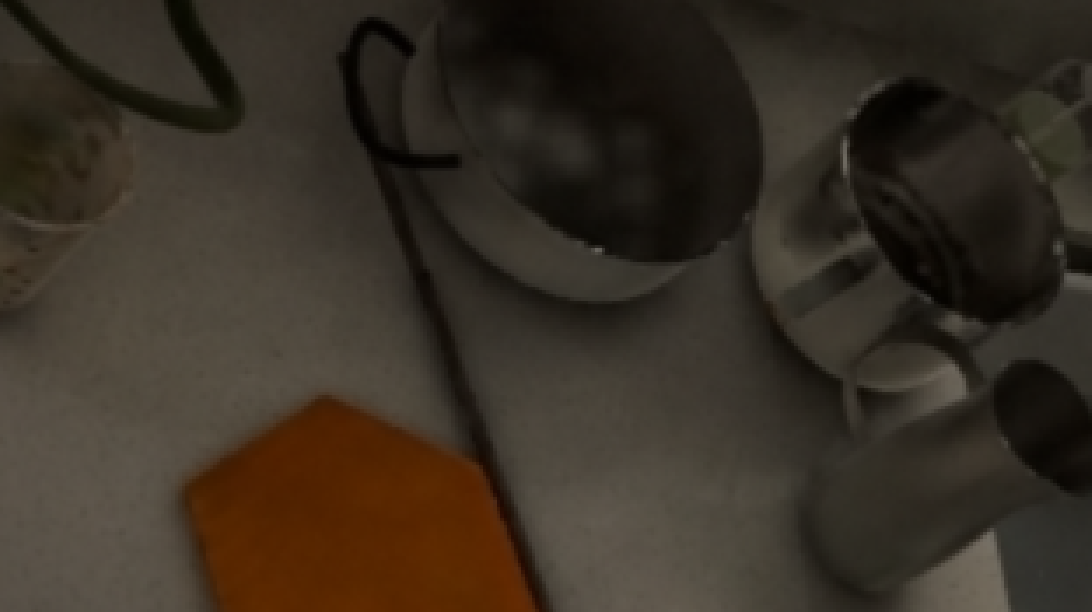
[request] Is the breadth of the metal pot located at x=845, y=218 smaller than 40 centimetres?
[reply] yep
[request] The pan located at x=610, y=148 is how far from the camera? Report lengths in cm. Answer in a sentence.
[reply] That's 121.3 centimetres.
